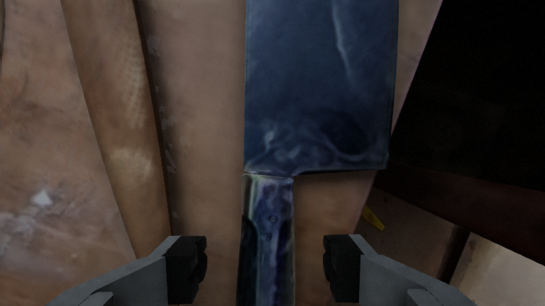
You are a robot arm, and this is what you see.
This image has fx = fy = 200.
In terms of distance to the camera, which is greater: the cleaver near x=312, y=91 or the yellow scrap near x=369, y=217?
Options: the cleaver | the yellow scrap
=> the yellow scrap
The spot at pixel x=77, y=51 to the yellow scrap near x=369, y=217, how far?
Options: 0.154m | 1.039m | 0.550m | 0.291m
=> 1.039m
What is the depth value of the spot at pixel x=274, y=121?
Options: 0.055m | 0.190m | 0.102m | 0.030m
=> 0.102m
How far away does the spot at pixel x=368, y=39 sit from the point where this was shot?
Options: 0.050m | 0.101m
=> 0.101m
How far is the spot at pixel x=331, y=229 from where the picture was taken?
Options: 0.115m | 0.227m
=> 0.115m
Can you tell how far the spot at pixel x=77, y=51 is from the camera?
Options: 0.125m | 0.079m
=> 0.079m
